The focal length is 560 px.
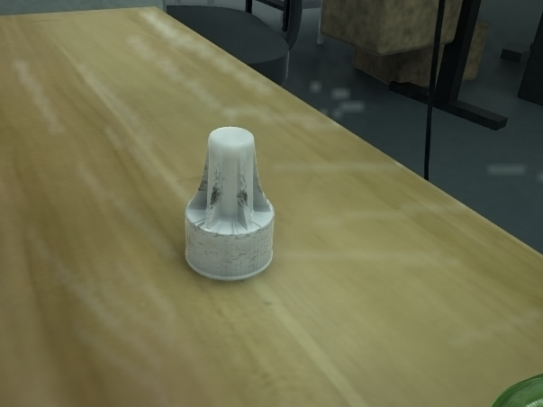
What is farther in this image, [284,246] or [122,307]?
[284,246]

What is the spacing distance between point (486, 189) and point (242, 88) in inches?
57.70

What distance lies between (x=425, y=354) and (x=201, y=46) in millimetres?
292

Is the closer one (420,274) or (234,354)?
(234,354)

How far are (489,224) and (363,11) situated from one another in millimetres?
1761

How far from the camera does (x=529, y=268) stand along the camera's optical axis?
18.6 cm

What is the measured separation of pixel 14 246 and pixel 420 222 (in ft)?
0.46

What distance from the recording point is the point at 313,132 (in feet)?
0.89

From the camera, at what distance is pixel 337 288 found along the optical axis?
0.17 metres

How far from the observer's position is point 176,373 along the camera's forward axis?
140 millimetres

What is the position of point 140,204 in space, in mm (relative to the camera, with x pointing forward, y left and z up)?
(206, 49, -1)

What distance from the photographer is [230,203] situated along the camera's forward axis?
0.17 meters

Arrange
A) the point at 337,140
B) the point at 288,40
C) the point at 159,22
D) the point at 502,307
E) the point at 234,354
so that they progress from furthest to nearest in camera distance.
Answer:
the point at 288,40 > the point at 159,22 > the point at 337,140 > the point at 502,307 > the point at 234,354

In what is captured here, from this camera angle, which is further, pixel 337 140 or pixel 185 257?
pixel 337 140

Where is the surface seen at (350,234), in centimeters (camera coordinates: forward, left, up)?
(19.7, -2.8, -1.1)

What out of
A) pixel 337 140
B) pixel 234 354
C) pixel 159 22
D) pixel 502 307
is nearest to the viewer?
pixel 234 354

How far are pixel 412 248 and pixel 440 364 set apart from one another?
0.171 ft

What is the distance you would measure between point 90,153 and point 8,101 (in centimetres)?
7.7

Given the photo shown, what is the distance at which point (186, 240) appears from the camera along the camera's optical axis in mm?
174

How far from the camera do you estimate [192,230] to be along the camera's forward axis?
0.549ft

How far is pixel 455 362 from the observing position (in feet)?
0.49

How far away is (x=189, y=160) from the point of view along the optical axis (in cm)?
23.8

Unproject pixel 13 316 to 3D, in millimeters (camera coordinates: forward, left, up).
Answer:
(153, 71, -31)
